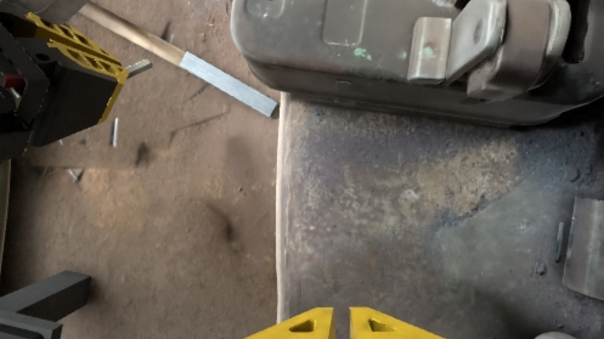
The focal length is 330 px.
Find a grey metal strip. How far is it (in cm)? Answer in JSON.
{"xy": [209, 75], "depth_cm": 45.9}
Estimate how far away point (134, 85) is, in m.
0.48
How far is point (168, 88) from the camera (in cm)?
47.3
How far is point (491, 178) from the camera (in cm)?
28.6
